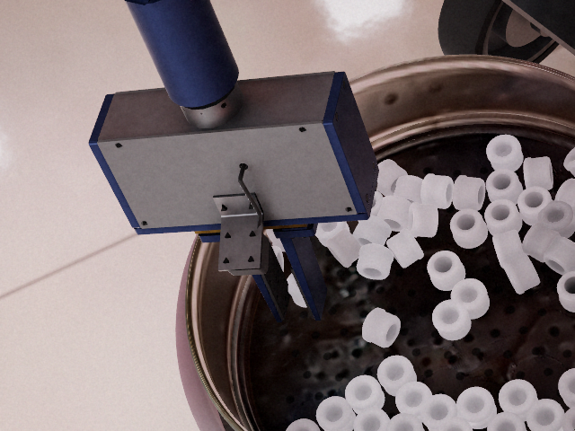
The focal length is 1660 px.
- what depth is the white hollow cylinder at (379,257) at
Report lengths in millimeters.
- 1128 mm
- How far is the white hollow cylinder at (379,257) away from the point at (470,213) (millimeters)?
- 68 mm
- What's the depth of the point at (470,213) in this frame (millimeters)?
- 1126 mm
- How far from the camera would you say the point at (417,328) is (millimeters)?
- 1112 mm
